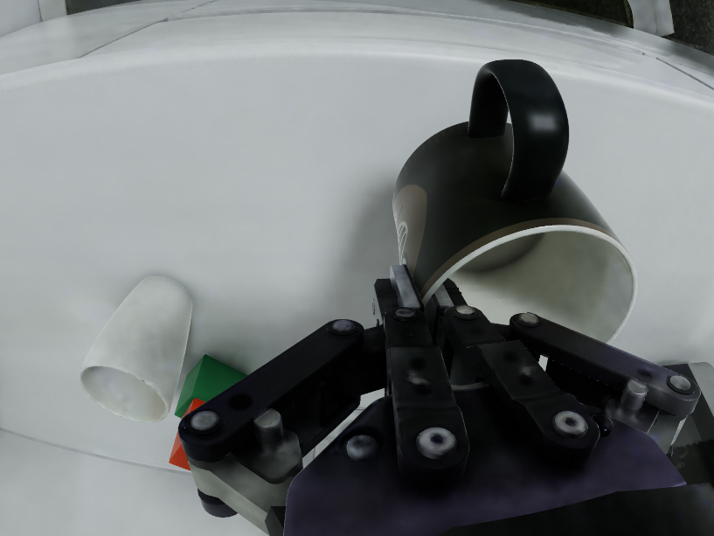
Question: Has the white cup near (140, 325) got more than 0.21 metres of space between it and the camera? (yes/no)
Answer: yes

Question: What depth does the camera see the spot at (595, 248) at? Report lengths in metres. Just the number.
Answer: 0.17

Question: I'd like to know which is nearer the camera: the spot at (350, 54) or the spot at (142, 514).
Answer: spot at (350, 54)

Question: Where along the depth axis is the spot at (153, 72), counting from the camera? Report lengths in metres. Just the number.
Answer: 0.23

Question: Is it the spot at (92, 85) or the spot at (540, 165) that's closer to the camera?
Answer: spot at (540, 165)

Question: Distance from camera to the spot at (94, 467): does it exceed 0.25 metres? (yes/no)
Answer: yes

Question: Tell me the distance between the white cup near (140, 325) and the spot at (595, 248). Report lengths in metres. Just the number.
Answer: 0.28

